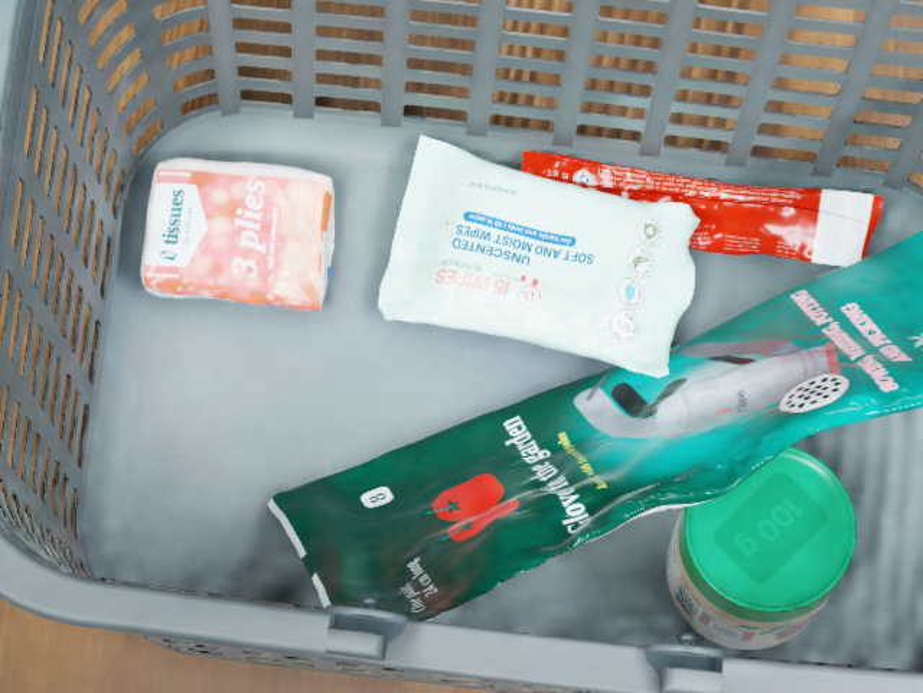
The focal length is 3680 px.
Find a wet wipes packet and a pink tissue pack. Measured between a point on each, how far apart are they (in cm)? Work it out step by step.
Wet wipes packet: at (470, 243), depth ≈ 149.5 cm
Pink tissue pack: at (235, 221), depth ≈ 149.2 cm
Difference across the image ≈ 9.6 cm
Depth difference = 149.5 - 149.2 = 0.3 cm
Straight-line distance = √(difference across the image² + depth difference²) = √(9.6² + 0.3²) = 9.6 cm
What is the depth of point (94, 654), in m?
1.50
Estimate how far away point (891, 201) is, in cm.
153.1
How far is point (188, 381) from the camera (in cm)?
150.5
